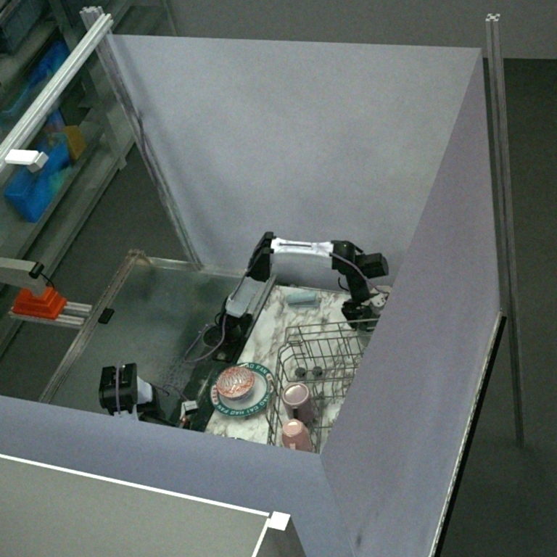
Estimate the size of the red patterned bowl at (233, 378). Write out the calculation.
True span ≈ 11.4 cm
Edge pixels: (216, 383), (253, 383)
Span in the image = 253 − 216 = 37 px
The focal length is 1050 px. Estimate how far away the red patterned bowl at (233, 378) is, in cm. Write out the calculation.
Distance from the camera = focal length × true span / span in the image = 1050 × 11.4 / 37 = 323.5 cm
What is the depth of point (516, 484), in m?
3.680
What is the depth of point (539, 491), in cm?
364.3
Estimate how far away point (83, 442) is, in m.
2.171
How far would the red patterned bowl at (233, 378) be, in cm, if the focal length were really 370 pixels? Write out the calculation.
Distance from the camera = focal length × true span / span in the image = 370 × 11.4 / 37 = 114.0 cm
